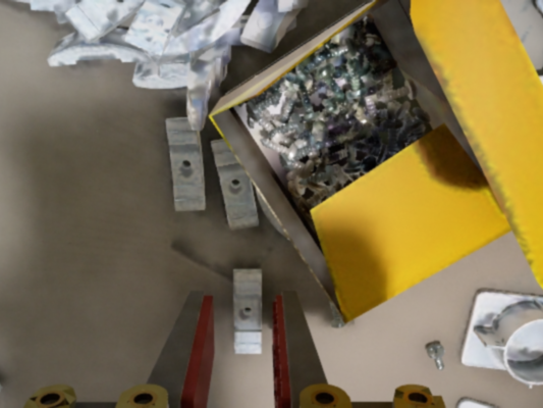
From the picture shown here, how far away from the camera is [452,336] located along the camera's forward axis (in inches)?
7.96

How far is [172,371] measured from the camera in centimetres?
13.6

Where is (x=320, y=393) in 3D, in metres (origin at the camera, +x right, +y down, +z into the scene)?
(0.011, 0.041, 0.121)

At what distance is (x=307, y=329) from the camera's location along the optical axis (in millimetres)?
157

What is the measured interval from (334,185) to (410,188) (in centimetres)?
3.3

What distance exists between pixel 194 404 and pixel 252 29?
3.79 inches

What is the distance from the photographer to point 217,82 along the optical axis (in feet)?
0.526

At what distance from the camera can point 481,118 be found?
8.7cm

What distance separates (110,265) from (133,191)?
28 mm

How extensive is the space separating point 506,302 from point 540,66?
0.079 m

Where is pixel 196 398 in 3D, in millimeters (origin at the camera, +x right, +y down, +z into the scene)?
(-18, 46, 132)

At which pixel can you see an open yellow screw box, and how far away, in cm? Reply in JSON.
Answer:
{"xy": [493, 151], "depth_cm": 8.8}

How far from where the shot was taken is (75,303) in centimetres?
19.6

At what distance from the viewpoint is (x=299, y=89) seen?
163 millimetres

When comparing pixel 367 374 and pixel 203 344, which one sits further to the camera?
pixel 367 374

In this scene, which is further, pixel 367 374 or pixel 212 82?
pixel 367 374

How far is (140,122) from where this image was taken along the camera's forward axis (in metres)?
0.179
